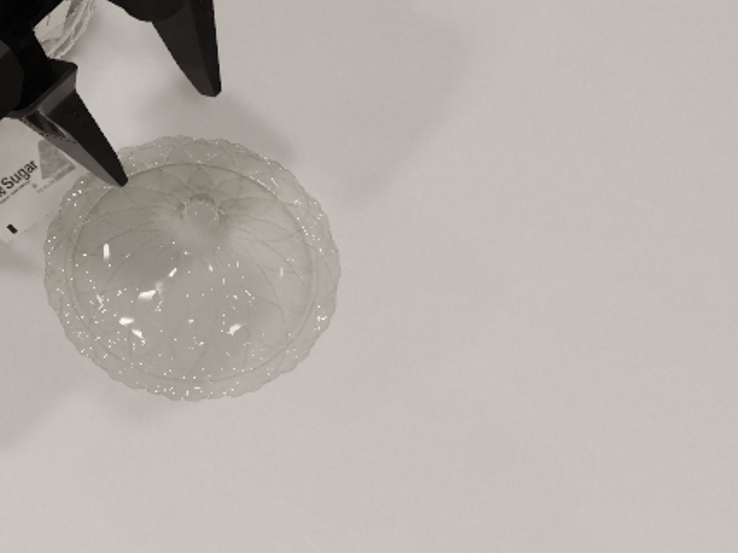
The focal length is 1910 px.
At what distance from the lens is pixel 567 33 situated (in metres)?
0.930

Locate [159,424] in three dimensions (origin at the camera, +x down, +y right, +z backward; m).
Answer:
(0.063, -0.088, -0.804)

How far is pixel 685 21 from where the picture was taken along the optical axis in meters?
0.944

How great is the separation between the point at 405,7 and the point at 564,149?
0.104 meters

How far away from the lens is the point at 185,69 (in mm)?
778

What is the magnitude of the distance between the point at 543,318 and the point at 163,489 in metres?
0.190

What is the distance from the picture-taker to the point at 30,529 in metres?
0.775

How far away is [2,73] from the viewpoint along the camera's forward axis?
0.670 meters

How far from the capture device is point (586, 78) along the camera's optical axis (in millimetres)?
920

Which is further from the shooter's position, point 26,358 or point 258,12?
point 258,12

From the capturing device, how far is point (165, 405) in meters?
0.809

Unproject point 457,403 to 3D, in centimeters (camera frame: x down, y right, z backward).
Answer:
(5.5, 3.8, -83.0)

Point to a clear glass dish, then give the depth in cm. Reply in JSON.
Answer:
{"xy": [154, 294], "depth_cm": 80.4}

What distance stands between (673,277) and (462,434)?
13.1 centimetres

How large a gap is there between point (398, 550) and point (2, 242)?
0.219m

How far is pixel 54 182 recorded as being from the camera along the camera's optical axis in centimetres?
84.7
